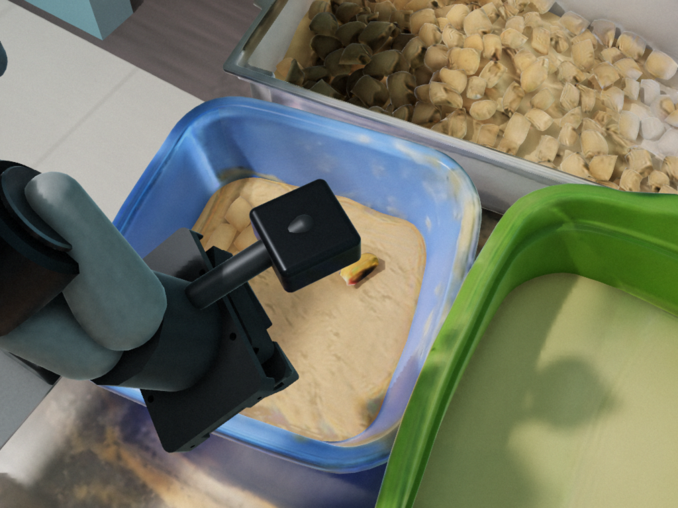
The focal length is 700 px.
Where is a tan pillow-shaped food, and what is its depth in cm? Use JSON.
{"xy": [239, 219], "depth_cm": 63.7}
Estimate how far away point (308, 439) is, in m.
0.47
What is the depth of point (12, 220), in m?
0.26
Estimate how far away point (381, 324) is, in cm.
60.5
